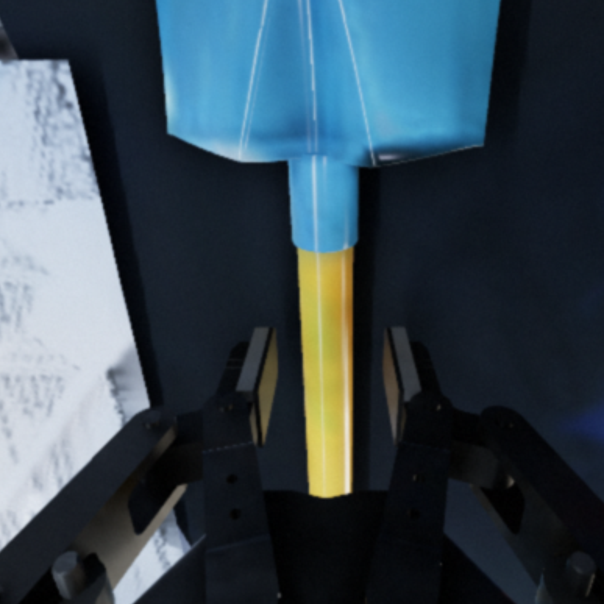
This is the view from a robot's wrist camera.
1. How far from the surface at column 159, row 431 is the surface at column 189, row 387?
Best guess: 80 millimetres.
2. Can you estimate how far the surface at column 122, row 433 is from the surface at column 570, row 100?
Roughly 165 millimetres.
3. What depth would a depth sensor at the camera report for the surface at column 255, row 31?
That's 125 millimetres.
4. how far apart the surface at column 266, row 300 and the surface at column 554, row 545
They're about 122 millimetres apart.
5. Which one is more distant from the lens: the surface at column 554, row 545 or the surface at column 122, row 433?
The surface at column 122, row 433.
6. How far off is the surface at column 159, row 431 from whoever took this picture?
The depth is 133 millimetres.
